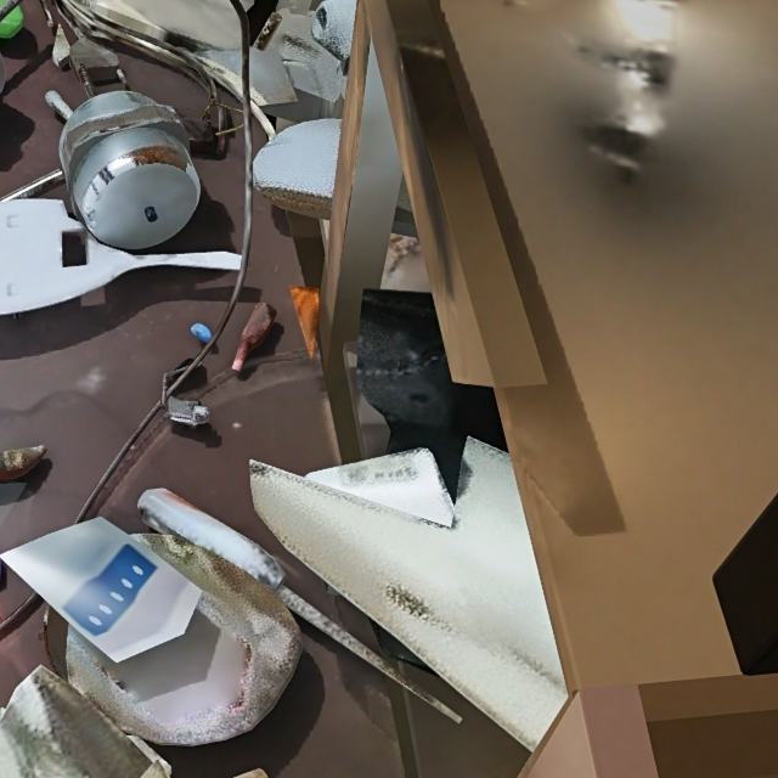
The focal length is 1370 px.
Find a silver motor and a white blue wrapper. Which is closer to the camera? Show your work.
Silver motor: at (122, 179), depth ≈ 87.2 cm
White blue wrapper: at (139, 609), depth ≈ 74.1 cm
Depths: 74.1 < 87.2
Answer: white blue wrapper
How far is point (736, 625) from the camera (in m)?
0.37
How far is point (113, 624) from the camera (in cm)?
73.9
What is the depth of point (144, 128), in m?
0.89
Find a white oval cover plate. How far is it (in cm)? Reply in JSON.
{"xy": [28, 274], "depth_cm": 89.2}
